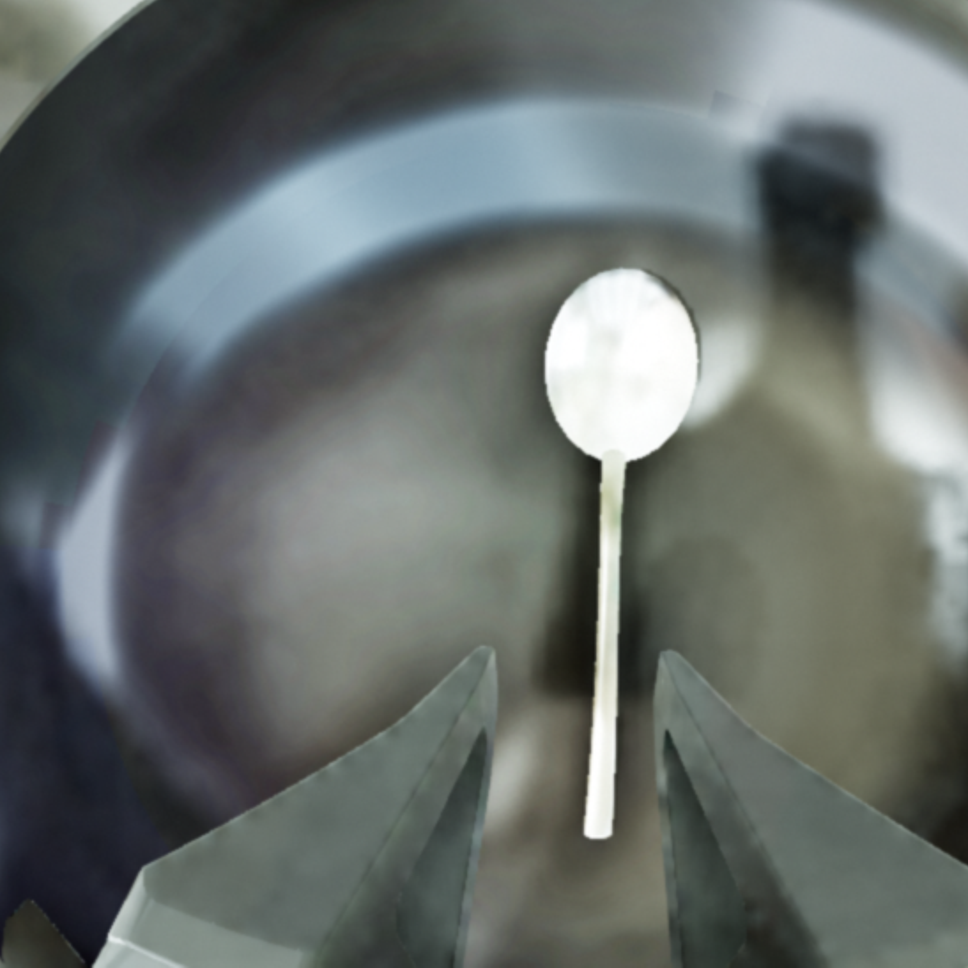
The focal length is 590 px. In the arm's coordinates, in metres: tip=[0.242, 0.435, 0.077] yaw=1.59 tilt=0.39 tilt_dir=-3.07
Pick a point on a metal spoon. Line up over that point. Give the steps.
Metal spoon: pixel (627, 377)
Spot straight below the gripper: (581, 610)
Offset right in the picture ≈ 0.010 m
Offset up in the picture ≈ 0.062 m
Picture right, in the arm's axes = (cos(yaw), sin(yaw)) = (cos(1.59), sin(1.59)) = (-0.019, 1.000)
Picture up, in the arm's axes = (-sin(yaw), cos(yaw)) = (-1.000, -0.019)
Move = offset right × picture right + offset up × picture up = 0.010 × (-0.019, 1.000) + 0.062 × (-1.000, -0.019) = (-0.062, 0.009) m
New position = tip + move = (0.242, 0.435) + (-0.062, 0.009) = (0.180, 0.444) m
Length of the move = √((-0.062)² + 0.009²) = 0.063 m
Already lined up (within 0.02 m)? 0.063 ≥ 0.02, so no
